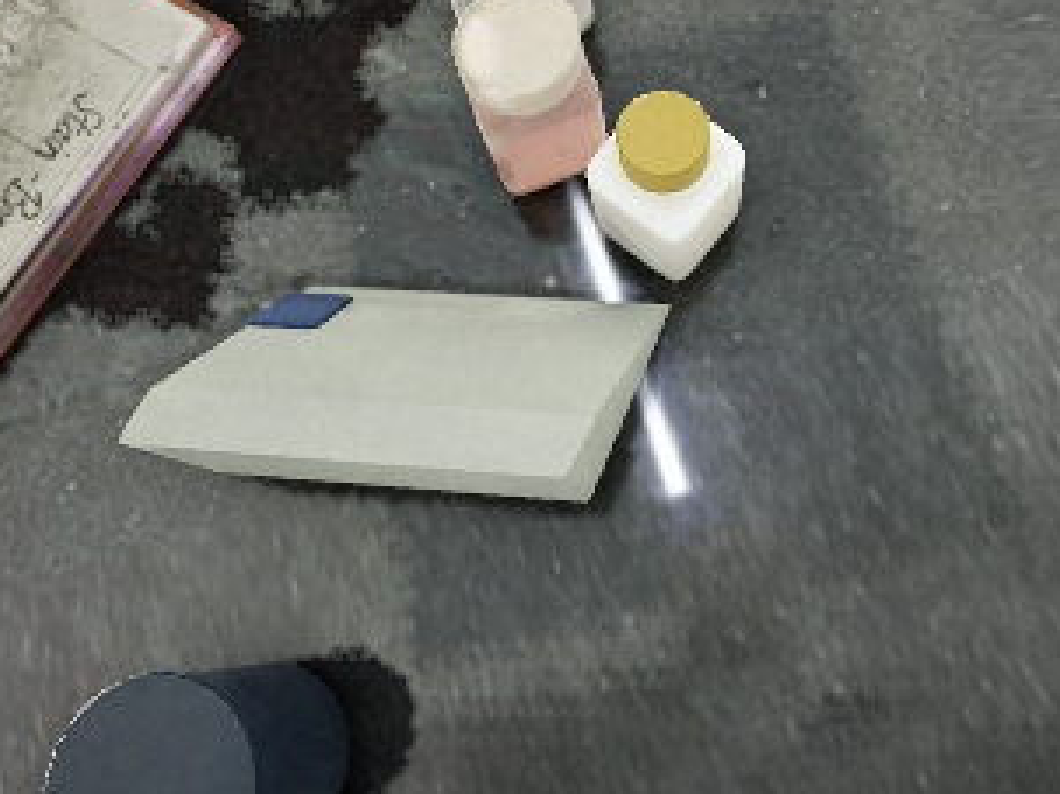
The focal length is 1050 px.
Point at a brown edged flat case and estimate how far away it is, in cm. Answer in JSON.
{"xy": [1, 155], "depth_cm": 37.8}
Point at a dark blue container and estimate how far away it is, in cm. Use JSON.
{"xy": [316, 739], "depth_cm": 29.3}
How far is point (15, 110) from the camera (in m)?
0.383
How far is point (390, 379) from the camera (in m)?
0.297
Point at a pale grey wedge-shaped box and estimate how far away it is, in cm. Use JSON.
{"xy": [365, 358], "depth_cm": 30.9}
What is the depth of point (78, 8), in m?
0.393
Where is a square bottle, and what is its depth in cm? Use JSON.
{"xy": [662, 225], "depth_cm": 30.6}
